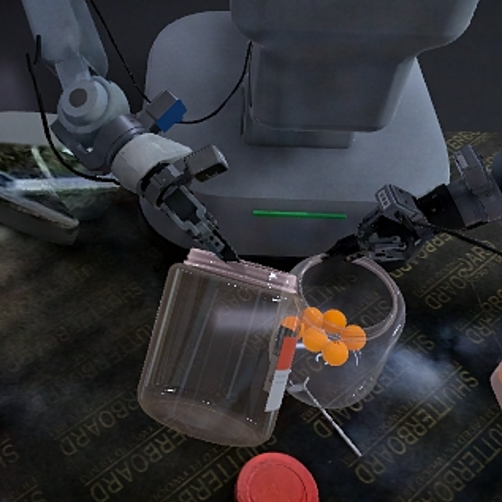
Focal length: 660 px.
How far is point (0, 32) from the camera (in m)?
1.862
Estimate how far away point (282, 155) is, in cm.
116.0
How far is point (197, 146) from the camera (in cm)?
118.1
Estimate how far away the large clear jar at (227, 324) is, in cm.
75.0
